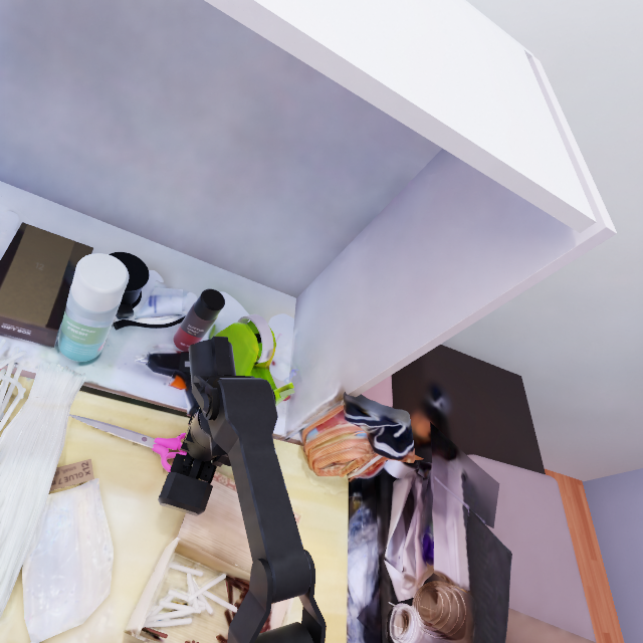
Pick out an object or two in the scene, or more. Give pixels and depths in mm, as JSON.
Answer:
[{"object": "red bottle", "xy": [212, 307], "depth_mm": 719}, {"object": "brown paper roll", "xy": [439, 615], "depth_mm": 673}, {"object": "small cardboard box", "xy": [199, 543], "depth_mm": 660}]

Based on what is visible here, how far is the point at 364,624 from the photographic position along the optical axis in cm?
78.8

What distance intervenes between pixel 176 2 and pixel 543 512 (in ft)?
3.640

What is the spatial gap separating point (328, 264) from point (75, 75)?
502 mm

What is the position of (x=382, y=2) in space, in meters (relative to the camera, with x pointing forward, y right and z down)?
(0.402, 0.052, -0.271)

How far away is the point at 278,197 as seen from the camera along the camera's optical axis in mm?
799

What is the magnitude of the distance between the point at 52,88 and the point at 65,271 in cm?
25.8

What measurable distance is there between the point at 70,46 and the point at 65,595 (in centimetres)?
69.5

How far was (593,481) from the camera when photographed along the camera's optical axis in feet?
6.641

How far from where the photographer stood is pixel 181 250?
3.012 feet

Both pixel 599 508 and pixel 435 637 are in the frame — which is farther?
pixel 599 508

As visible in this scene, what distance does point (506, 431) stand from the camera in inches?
46.28

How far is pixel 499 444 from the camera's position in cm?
113.8

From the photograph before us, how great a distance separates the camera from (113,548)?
0.638m

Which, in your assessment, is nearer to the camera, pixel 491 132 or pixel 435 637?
pixel 491 132

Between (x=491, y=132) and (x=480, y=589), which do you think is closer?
(x=491, y=132)

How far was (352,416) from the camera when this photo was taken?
712 millimetres

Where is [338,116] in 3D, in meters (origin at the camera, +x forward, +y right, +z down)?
(0.674, 0.024, -0.293)
